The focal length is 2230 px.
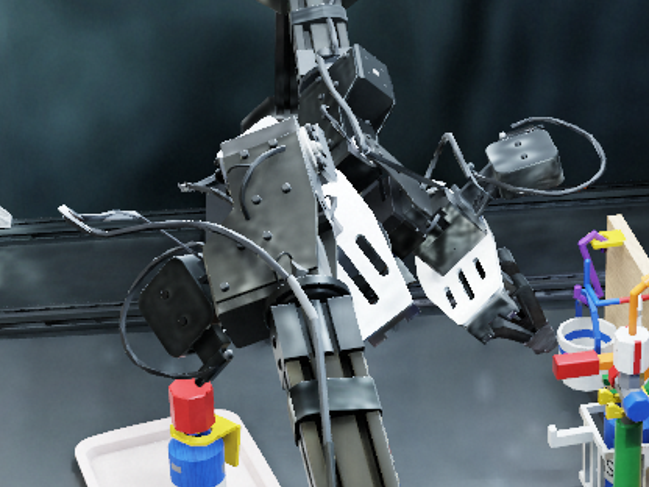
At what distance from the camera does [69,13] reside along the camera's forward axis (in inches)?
84.35

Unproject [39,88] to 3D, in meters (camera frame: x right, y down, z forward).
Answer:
(-0.277, -0.151, 2.183)

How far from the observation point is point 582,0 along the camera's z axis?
2.157 metres

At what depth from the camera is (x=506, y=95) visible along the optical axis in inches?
86.89

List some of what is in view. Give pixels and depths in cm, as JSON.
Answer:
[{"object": "nozzle", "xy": [627, 362], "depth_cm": 157.2}]

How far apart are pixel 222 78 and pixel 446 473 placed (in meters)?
0.544

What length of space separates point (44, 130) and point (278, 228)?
108.7 centimetres

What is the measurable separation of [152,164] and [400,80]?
26.3 centimetres

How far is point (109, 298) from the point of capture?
2.142 meters

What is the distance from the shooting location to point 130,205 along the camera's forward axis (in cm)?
226.3

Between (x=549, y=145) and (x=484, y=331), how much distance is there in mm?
141

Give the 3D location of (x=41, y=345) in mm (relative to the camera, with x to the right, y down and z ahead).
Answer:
(-262, 95, 2070)

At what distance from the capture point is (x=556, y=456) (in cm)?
188.2

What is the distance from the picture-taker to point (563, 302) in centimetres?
210.3

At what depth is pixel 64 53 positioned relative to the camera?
2165mm
